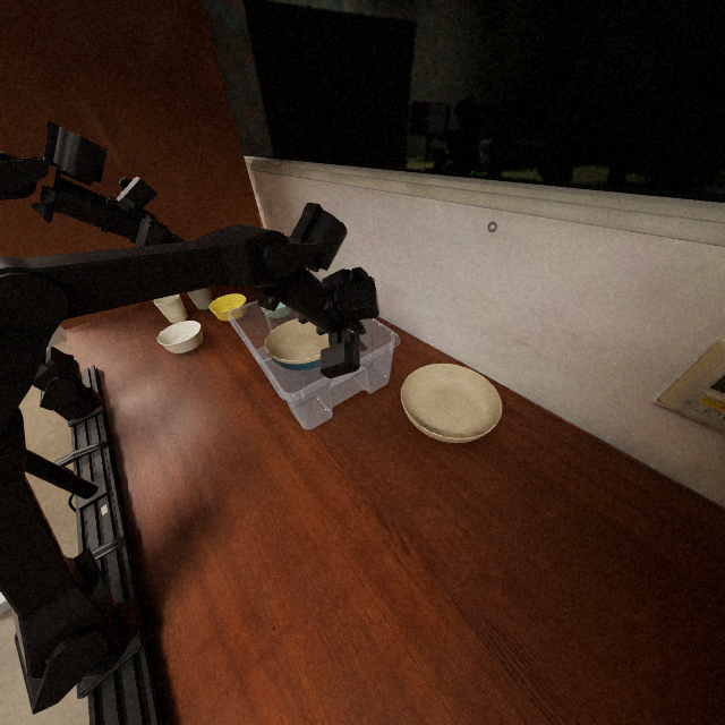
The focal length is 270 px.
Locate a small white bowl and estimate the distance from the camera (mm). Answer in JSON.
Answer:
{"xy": [176, 340], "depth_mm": 851}

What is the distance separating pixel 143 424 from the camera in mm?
624

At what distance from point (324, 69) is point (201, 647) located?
112.4 cm

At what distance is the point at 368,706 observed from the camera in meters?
0.309

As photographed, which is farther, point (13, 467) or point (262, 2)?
point (262, 2)

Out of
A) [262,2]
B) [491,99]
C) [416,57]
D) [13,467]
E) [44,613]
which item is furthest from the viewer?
[262,2]

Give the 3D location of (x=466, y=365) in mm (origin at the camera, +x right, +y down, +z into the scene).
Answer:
(267, 7, 702)

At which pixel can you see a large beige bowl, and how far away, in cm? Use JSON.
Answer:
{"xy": [444, 411], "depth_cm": 59.3}

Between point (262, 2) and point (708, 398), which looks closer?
point (708, 398)

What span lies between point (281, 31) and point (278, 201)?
42.0 cm

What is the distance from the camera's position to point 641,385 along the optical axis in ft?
1.437

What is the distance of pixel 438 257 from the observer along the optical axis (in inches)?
24.00

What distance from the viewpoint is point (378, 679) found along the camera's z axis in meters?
0.323

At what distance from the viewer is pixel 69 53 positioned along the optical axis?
0.688m

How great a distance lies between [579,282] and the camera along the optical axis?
1.425 feet

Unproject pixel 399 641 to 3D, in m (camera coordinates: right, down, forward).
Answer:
(0.047, 0.354, 0.345)

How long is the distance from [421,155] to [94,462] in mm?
915

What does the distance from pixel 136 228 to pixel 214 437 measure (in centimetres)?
43.5

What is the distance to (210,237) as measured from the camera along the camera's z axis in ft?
0.888
